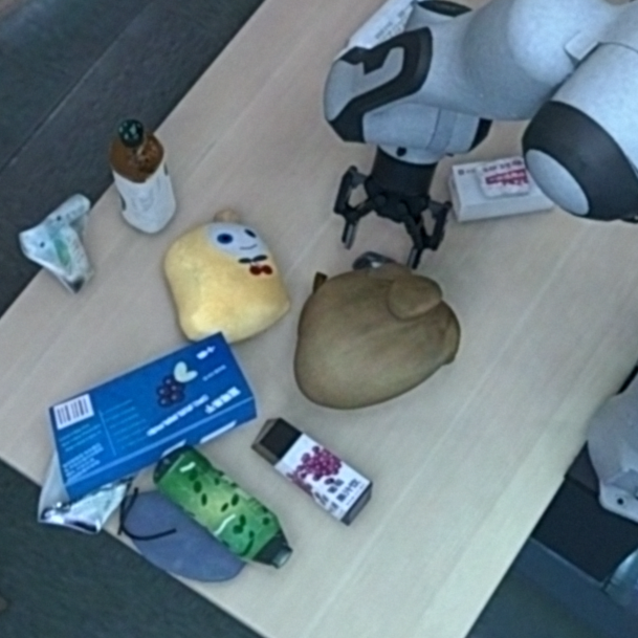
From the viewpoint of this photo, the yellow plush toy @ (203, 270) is 5.2 ft away.
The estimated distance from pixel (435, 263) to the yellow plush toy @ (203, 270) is 1.0 ft.
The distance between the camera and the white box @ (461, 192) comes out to 5.4 ft.
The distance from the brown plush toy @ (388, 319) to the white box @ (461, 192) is 0.9 ft.
